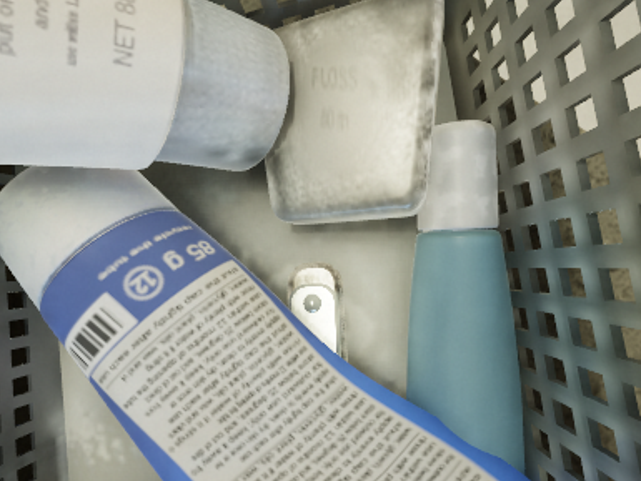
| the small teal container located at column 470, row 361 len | 0.069 metres. |
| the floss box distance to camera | 0.076 metres. |
